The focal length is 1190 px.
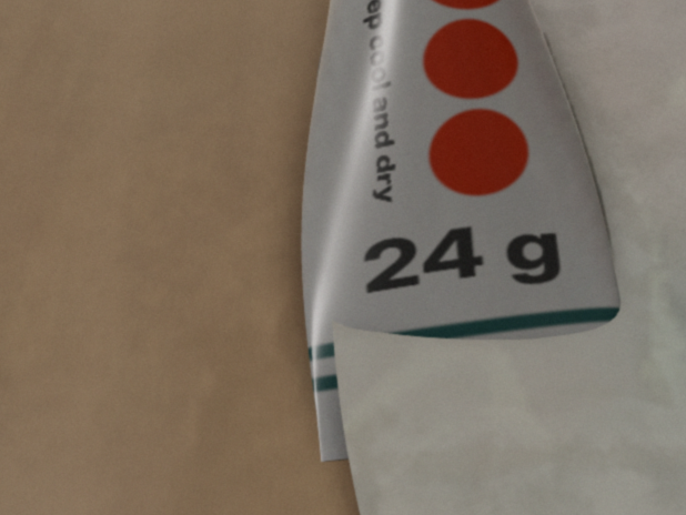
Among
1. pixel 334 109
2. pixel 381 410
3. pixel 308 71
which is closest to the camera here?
pixel 381 410

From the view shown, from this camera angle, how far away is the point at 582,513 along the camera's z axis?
11.8 cm

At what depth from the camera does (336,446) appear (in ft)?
0.42

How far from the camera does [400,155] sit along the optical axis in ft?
0.47

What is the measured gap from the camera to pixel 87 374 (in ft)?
0.45

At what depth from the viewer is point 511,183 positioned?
0.466 ft

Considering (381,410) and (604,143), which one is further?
(604,143)

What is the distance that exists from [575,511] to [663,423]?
0.01 m

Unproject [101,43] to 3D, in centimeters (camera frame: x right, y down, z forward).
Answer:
(-3.6, -3.2, 18.1)

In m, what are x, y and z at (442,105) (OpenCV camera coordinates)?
(0.012, -0.019, 0.146)

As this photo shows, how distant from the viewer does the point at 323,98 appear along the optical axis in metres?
0.15

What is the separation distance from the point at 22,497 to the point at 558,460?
0.06 meters

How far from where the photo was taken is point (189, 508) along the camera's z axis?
0.412 feet

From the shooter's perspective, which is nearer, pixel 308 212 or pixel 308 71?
pixel 308 212

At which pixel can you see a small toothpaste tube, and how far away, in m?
[414,97], 0.147 m

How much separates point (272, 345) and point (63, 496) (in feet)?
0.09

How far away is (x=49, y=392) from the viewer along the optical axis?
137mm
